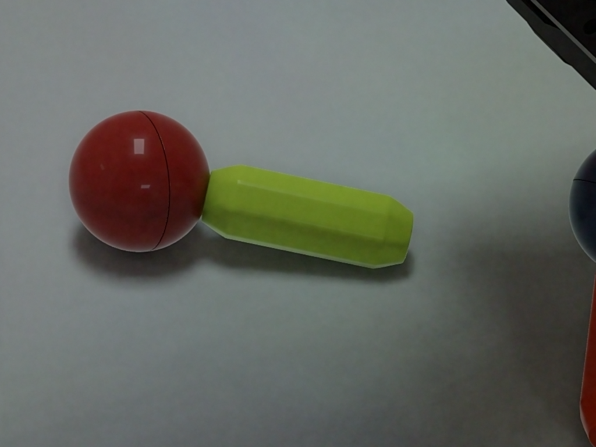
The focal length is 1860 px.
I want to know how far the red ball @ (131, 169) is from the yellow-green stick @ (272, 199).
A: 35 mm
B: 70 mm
A
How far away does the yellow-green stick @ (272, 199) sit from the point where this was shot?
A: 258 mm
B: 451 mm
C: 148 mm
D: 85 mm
B
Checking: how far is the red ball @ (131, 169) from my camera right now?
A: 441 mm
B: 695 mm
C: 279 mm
A
